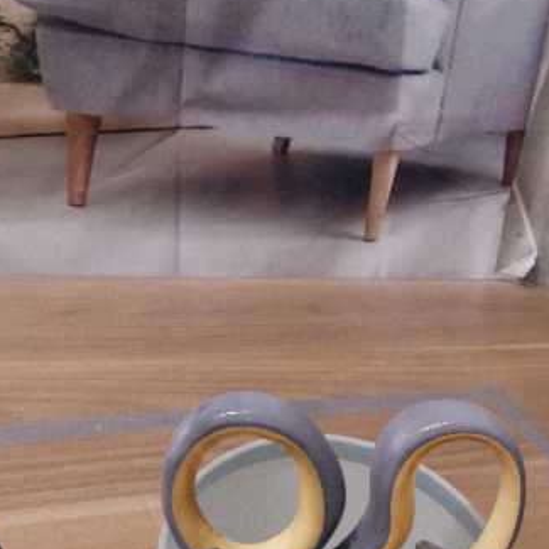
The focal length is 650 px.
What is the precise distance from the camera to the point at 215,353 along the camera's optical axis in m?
0.600

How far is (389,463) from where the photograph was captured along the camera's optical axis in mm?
156

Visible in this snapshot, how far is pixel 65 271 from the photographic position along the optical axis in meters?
0.721

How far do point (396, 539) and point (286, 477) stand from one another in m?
0.058

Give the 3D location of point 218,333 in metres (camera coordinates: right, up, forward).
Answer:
(-0.051, -0.054, 0.634)

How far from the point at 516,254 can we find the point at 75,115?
62.6 centimetres

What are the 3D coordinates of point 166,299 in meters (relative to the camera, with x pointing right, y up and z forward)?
(-0.108, -0.024, 0.686)

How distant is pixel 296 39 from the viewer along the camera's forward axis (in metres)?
0.675

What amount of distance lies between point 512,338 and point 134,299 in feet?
1.324

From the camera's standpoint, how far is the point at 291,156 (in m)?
0.727

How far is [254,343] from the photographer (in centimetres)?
62.5

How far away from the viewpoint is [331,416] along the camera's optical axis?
532 millimetres

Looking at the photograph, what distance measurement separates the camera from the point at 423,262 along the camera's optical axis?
0.840 meters

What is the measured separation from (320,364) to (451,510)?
409 millimetres

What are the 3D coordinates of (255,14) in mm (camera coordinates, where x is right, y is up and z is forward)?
(-18, 267, 655)

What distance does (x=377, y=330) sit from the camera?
2.238ft
